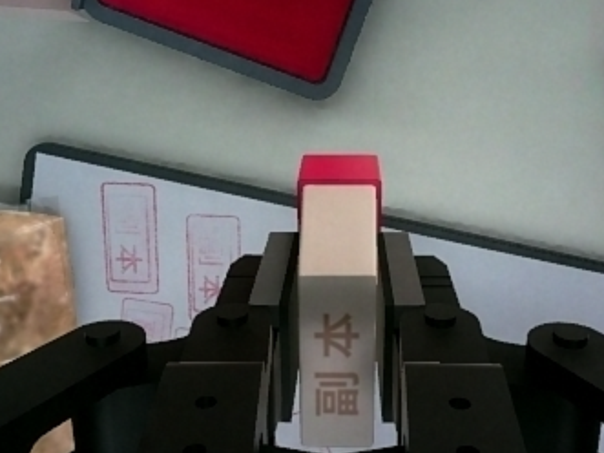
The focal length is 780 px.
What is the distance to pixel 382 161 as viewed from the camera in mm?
254

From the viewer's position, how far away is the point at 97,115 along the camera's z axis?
0.831 ft

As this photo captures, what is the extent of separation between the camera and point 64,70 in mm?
249

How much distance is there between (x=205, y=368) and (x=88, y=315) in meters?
0.18

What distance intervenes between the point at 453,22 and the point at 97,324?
16.3 cm

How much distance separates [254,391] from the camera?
92 mm

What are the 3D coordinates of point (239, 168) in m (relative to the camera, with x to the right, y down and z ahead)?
(-0.020, -0.019, 0.257)

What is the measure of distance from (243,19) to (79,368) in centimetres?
14.9

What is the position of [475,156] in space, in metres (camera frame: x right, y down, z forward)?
(0.056, -0.023, 0.251)

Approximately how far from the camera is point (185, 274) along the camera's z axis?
26.4 centimetres

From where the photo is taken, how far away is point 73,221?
0.853 feet

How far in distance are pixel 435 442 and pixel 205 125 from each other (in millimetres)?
185

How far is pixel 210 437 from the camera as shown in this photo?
8.4 centimetres

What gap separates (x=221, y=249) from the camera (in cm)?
26.0

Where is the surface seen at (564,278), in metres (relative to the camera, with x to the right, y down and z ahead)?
(0.088, 0.017, 0.257)

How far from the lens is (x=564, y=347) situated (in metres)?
0.11

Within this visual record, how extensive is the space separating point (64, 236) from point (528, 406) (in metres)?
0.18

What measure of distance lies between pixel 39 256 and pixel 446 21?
0.15 m
